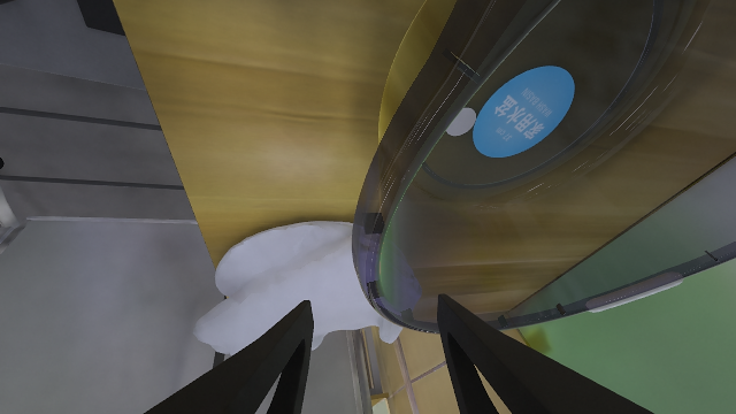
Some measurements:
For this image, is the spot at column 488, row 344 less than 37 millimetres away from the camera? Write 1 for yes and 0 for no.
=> 0
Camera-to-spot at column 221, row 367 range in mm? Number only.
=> 63
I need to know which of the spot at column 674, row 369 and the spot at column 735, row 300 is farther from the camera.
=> spot at column 674, row 369
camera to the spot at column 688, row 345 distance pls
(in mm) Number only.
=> 458
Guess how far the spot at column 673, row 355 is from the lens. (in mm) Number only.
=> 476
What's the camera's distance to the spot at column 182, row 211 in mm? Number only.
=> 1222
